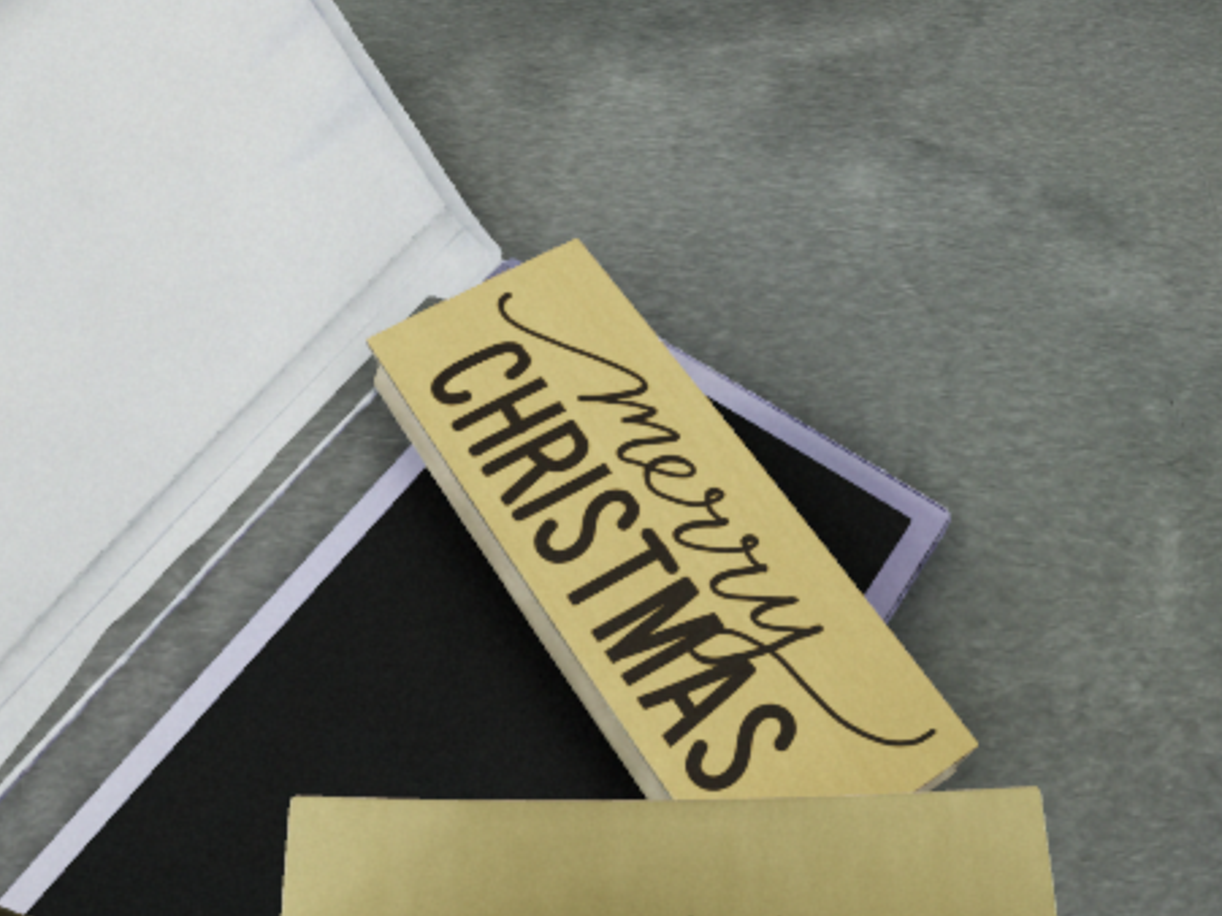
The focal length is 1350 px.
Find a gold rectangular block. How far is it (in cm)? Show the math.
Location: (537, 386)
Edge pixels: (545, 646), (766, 473)
Size in the image = √((766 - 545)² + (646 - 473)²) = 281 px
Real size ≈ 5.4 cm
Depth = focal length × real size / size in the image = 1350 × 5.4 / 281 = 25.9 cm
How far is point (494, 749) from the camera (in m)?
0.251
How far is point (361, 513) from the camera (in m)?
0.279
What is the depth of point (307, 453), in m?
0.292
